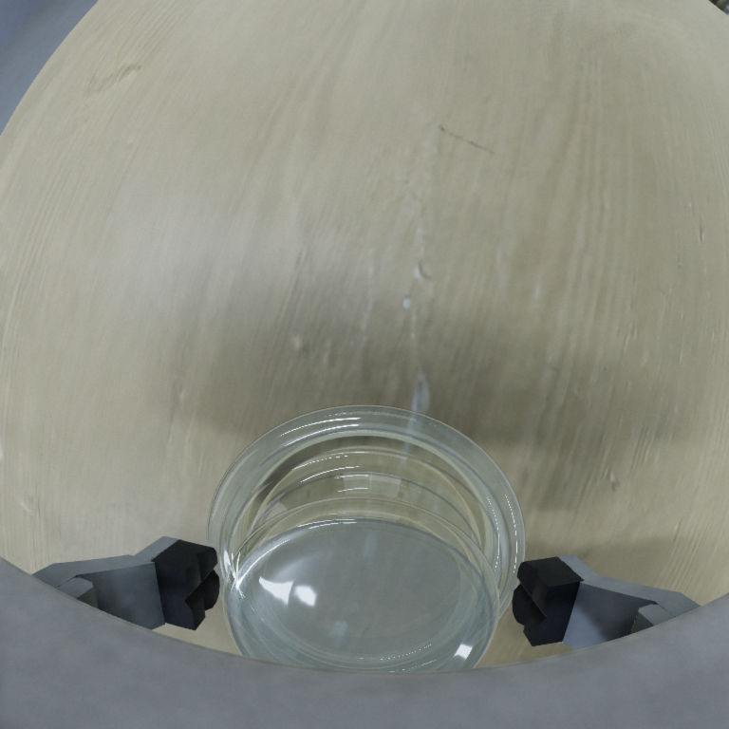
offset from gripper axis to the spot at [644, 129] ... 5.1 inches to the right, then 6.6 inches up
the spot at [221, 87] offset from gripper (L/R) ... 2.5 inches to the left
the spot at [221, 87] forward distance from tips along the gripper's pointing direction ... 1.0 inches
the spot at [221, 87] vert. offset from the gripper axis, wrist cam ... 7.0 inches up
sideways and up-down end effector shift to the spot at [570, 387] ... 2.6 inches to the right, then 2.0 inches up
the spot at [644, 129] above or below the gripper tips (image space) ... above
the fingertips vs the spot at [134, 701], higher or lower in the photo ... higher
